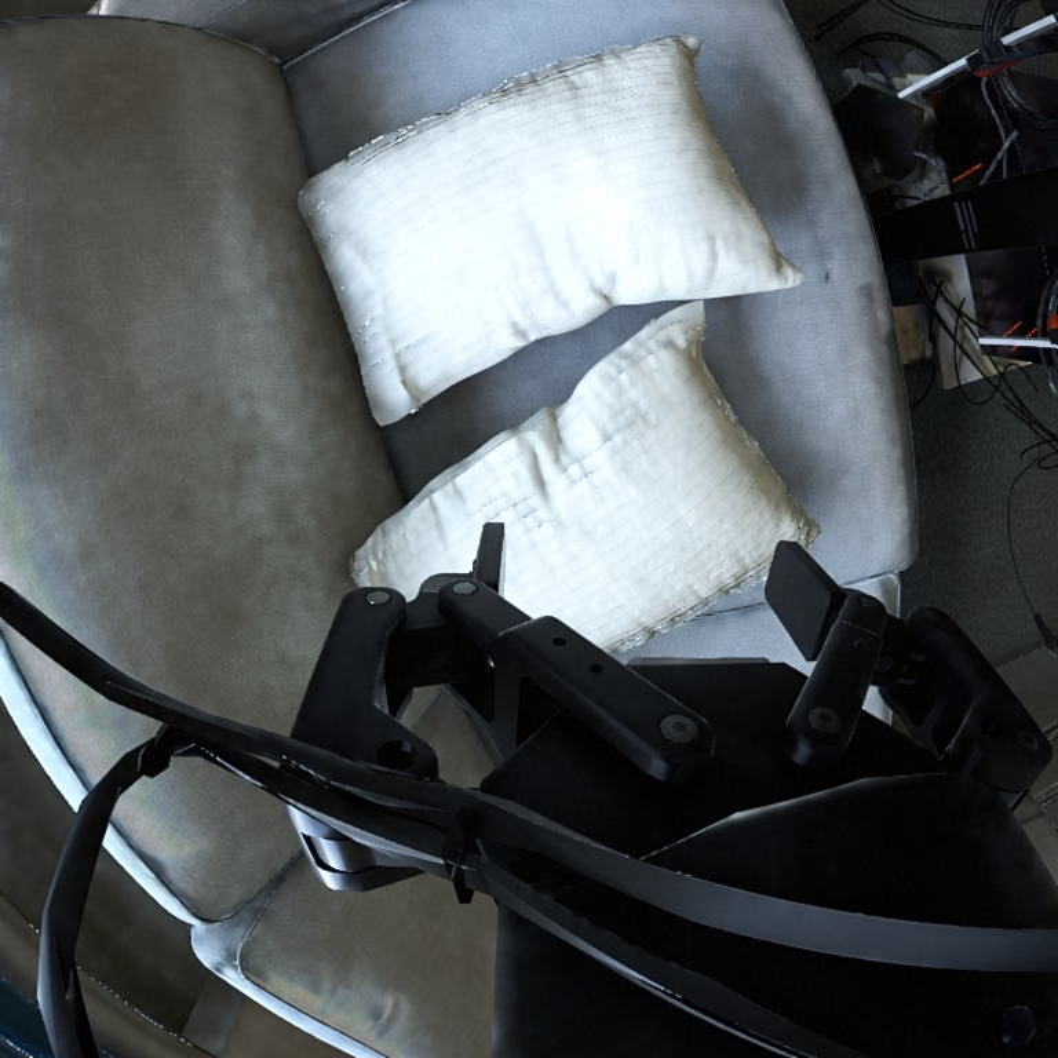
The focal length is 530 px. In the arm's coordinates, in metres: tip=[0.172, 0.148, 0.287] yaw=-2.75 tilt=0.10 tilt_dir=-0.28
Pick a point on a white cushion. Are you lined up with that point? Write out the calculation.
White cushion: pixel (509, 244)
Spot straight below the gripper: (604, 416)
Error right in the image ≈ -0.084 m
Error up in the image ≈ 0.135 m
Image right, in the arm's axes = (cos(yaw), sin(yaw)) = (cos(-2.75), sin(-2.75)) = (-0.924, -0.382)
Image up, in the arm's axes = (-sin(yaw), cos(yaw)) = (0.382, -0.924)
Move = error right · image right + error up · image up = -0.084 · (-0.924, -0.382) + 0.135 · (0.382, -0.924) = (0.129, -0.093) m
Goal = tip + move = (0.172, 0.148) + (0.129, -0.093) = (0.301, 0.055) m
Distance to move = √(0.129² + (-0.093)²) = 0.159 m
Lined up (within 0.02 m)? 0.159 ≥ 0.02, so no
